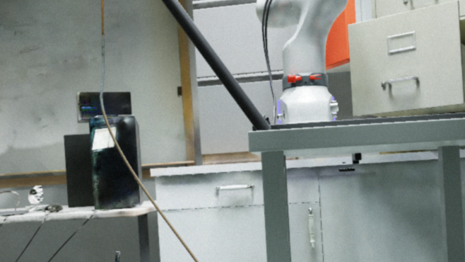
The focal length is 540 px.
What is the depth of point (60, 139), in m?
3.003
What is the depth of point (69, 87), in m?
2.995
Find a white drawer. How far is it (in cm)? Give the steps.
Location: (218, 195)
Opposite edges: (208, 173), (210, 207)
Span in the image = √((210 − 208)² + (207 − 173)²) = 34 px
Real span ≈ 12.5 cm
Distance from the camera = focal length × real span ÷ span in the image = 540 × 12.5 ÷ 34 = 198.5 cm
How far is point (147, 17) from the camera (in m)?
2.958
